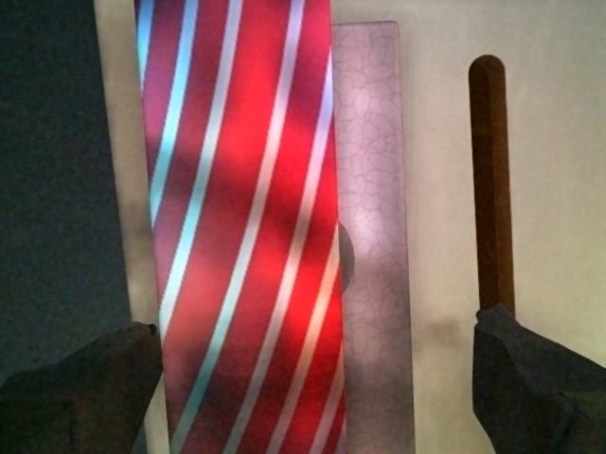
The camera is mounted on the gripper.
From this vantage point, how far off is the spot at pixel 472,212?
about 10.8 centimeters

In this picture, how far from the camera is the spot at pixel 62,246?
about 22.1 centimeters

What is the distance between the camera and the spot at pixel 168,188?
about 7.3 centimeters

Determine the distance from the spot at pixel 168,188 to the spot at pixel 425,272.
about 5.8 centimeters

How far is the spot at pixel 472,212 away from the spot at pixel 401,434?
about 4.5 centimeters

